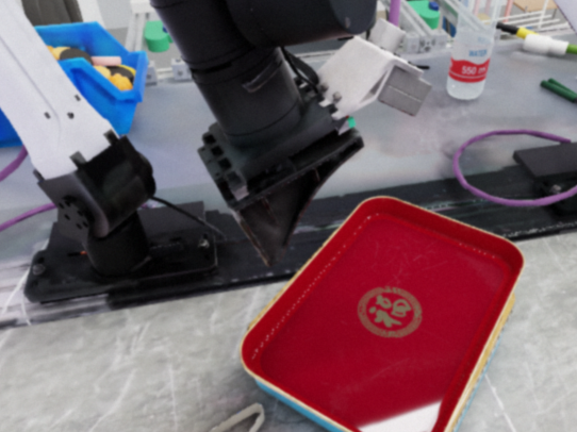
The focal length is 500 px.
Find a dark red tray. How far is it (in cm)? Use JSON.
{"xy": [391, 349], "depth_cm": 40.4}
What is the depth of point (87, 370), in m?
0.475
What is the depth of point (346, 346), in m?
0.407
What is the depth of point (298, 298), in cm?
44.2
